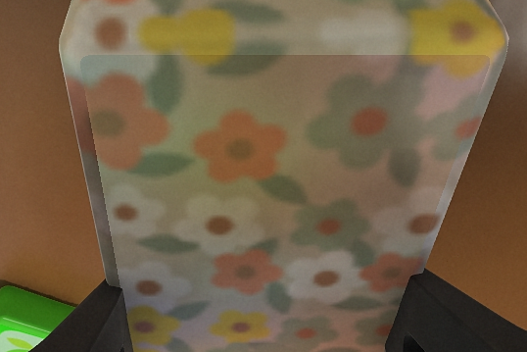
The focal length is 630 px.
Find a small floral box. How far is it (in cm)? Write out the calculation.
Pixel: (228, 218)
Edges: (89, 197), (452, 197)
Size in pixels = 452 - 89 = 363 px
True size ≈ 5.2 cm
Depth = focal length × true size / size in pixels = 630 × 5.2 / 363 = 9.0 cm
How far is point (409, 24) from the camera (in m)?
0.072
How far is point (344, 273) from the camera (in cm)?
10.2
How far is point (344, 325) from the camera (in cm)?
11.3
